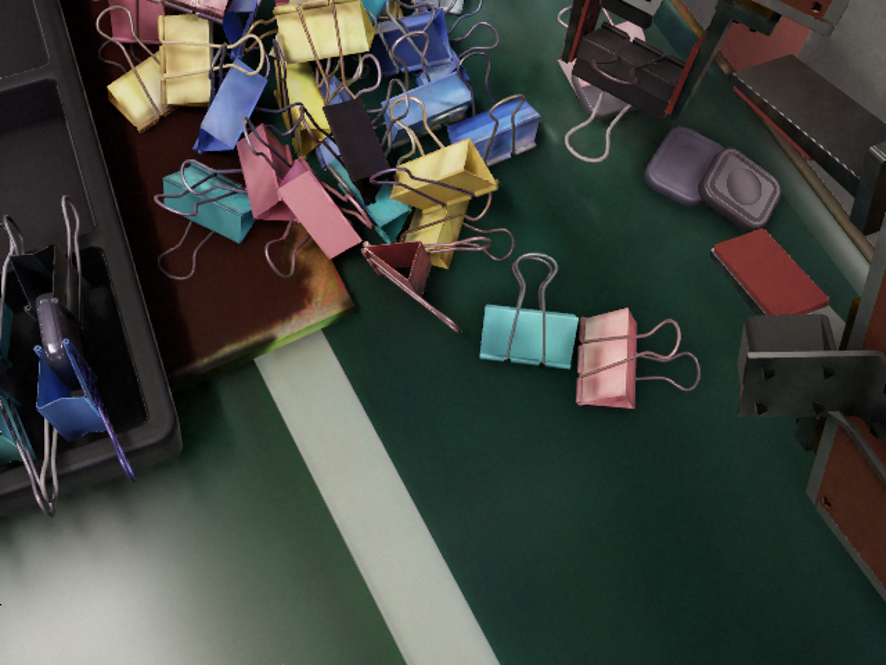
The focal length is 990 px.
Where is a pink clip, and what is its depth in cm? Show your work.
Location: (265, 172)
Edges: (236, 192), (263, 123)
Size in the image = √((263 - 236)² + (192 - 123)²) = 74 px
Actual size ≈ 4.3 cm
Distance from the camera = focal length × actual size / size in the image = 990 × 4.3 / 74 = 57.5 cm
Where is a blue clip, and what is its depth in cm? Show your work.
Location: (240, 94)
Edges: (200, 153), (262, 76)
Size in the image = √((262 - 200)² + (153 - 76)²) = 99 px
Actual size ≈ 5.9 cm
Distance from the camera = focal length × actual size / size in the image = 990 × 5.9 / 99 = 59.0 cm
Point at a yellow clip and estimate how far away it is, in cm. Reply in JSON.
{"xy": [122, 93], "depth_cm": 59.3}
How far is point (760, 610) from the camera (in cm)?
52.3
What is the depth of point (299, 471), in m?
0.547
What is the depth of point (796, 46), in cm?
119.8
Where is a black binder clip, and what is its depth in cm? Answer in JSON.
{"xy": [620, 76], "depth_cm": 48.6}
